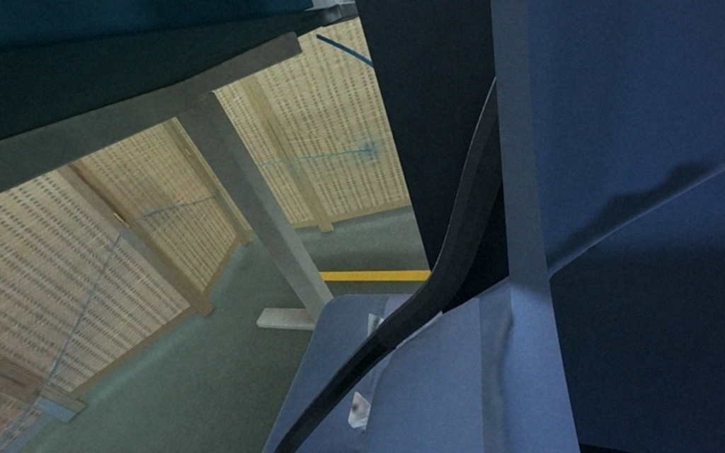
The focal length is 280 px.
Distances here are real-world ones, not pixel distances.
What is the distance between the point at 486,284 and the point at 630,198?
0.14m

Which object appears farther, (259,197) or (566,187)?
(259,197)

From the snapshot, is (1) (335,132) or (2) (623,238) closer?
(2) (623,238)

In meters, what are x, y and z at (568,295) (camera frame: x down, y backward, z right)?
(0.028, -0.116, 0.084)

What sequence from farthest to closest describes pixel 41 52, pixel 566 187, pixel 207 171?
pixel 207 171 → pixel 41 52 → pixel 566 187

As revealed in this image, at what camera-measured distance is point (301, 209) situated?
1.38m

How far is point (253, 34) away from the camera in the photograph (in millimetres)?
311

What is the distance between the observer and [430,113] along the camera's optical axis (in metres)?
0.14

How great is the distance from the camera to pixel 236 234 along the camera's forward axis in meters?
1.55

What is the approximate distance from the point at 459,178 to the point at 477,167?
4.7cm

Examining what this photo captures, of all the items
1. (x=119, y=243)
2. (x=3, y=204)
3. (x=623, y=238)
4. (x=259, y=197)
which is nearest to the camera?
(x=623, y=238)

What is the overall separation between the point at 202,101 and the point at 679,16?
63.5cm

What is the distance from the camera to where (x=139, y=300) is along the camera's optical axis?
3.414 feet

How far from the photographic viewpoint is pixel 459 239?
12.4cm

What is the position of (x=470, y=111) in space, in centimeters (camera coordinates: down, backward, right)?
(-5.3, -13.0, 4.9)

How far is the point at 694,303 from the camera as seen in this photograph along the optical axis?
10.3cm

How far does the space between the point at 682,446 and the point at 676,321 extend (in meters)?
0.12

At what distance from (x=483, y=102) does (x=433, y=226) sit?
7.5cm

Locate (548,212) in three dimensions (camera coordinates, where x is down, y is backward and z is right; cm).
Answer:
(-0.3, -6.7, 4.4)

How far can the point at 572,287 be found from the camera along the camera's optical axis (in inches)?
4.44

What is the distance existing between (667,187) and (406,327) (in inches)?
4.72

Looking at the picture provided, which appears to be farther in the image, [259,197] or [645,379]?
[259,197]

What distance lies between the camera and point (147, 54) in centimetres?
20.1
